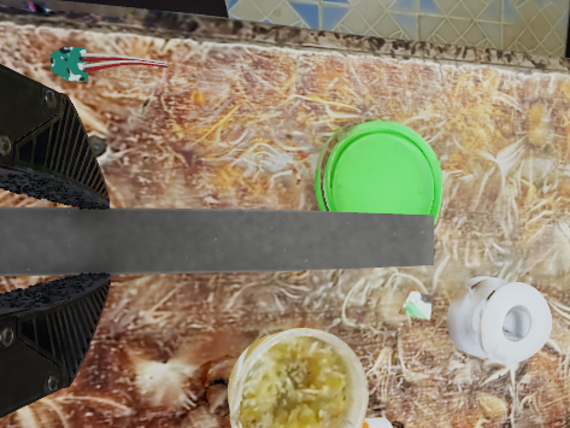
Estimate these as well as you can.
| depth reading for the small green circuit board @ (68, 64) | 248 mm |
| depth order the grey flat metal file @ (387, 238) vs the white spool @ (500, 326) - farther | the white spool |
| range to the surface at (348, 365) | 266 mm |
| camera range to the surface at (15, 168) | 138 mm |
